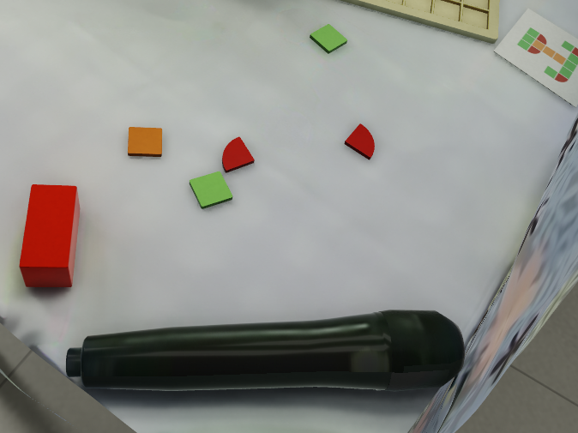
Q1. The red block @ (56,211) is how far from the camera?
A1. Roughly 44 cm

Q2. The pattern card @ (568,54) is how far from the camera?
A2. Roughly 66 cm

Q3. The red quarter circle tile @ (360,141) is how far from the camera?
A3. Roughly 55 cm

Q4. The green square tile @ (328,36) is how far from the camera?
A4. Roughly 61 cm

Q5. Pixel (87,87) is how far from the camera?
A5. Roughly 54 cm

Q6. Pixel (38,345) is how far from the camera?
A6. Roughly 43 cm

